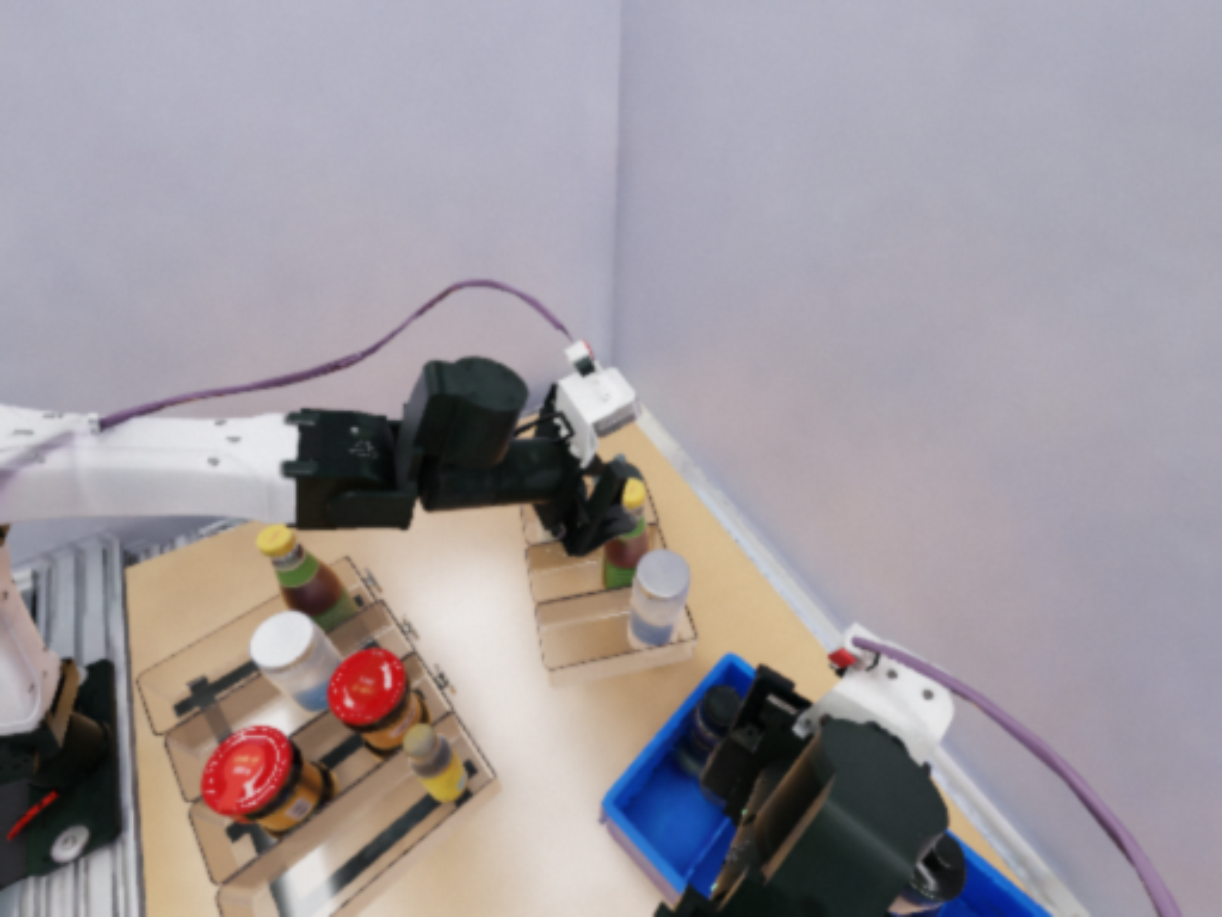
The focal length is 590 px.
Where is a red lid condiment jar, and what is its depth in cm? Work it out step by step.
Position in the image: (316, 786)
Endpoints: (257, 822), (318, 762)
Apparent span = √((318 − 257)² + (822 − 762)²) = 86 px
True span ≈ 7.6 cm
Distance from the camera = focal length × true span / apparent span = 590 × 7.6 / 86 = 52.1 cm
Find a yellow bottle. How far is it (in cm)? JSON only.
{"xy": [452, 774], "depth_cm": 53.7}
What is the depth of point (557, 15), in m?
0.653
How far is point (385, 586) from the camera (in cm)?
74.5
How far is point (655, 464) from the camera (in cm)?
89.3
